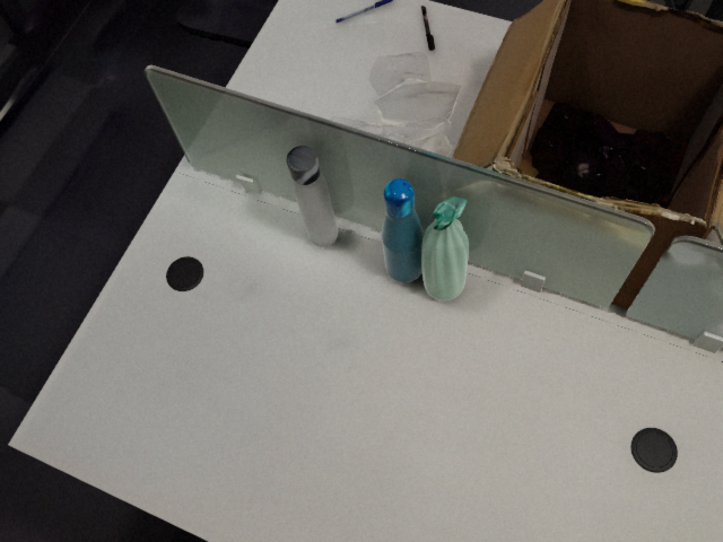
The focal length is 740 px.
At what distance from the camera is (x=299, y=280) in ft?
4.57

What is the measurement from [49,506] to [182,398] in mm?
955

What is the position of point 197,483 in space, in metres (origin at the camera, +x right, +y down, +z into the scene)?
(-0.277, 0.359, 1.252)

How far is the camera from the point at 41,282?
2293 millimetres

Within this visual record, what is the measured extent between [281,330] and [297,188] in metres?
0.28

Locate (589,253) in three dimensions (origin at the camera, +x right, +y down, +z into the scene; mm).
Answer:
(357, -27, 1166)

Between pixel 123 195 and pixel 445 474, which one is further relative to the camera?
pixel 123 195

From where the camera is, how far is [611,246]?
1.12m

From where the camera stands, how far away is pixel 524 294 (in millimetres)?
1343

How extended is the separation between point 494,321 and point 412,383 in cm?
18.5

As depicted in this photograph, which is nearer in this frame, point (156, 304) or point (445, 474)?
point (445, 474)

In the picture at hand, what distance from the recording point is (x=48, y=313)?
2.25m

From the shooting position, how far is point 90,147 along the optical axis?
249.4 cm

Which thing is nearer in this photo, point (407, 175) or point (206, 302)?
point (407, 175)

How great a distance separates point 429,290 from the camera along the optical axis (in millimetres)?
1324

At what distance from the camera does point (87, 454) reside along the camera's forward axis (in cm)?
128.9

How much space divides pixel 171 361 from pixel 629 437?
2.639 ft
